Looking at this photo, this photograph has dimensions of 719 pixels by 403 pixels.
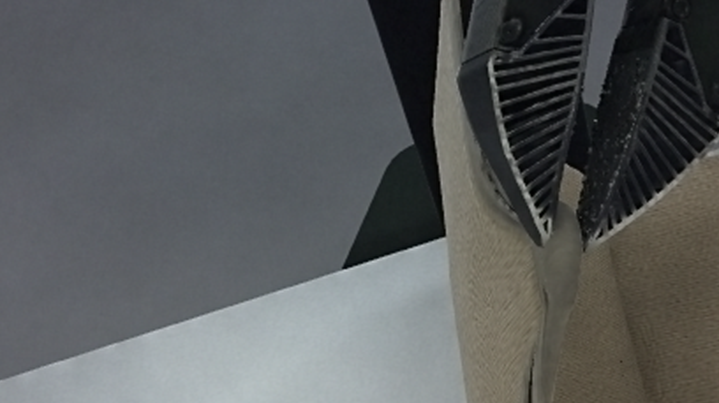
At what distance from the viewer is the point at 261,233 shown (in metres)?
1.877

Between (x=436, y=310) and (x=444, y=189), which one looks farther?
(x=436, y=310)

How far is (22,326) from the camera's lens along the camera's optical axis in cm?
187.0

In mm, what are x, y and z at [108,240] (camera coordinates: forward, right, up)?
(1971, -408, -63)

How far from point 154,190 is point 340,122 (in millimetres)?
334

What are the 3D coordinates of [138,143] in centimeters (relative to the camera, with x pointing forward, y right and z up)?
(215.4, -39.2, 10.3)

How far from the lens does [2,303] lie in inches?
75.79

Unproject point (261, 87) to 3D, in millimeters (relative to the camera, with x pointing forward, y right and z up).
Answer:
(2179, -175, 205)

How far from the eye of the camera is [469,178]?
392mm

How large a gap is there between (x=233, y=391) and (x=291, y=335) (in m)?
0.039

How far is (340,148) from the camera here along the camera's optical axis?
77.95 inches

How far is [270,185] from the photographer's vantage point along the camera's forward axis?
1.959 meters

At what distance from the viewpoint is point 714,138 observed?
0.328 metres

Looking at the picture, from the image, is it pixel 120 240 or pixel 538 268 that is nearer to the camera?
pixel 538 268

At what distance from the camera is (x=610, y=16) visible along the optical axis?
2.045 meters

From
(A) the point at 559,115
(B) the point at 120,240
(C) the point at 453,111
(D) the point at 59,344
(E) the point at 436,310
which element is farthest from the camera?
(B) the point at 120,240

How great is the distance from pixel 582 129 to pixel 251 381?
0.567 metres

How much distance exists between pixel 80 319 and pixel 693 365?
4.870ft

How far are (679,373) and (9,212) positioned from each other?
70.53 inches

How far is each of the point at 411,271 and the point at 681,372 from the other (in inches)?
5.84

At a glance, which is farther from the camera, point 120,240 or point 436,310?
point 120,240

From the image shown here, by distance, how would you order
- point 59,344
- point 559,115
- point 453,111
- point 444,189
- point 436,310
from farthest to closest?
point 59,344 → point 436,310 → point 444,189 → point 453,111 → point 559,115

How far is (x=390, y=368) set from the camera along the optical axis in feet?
1.746
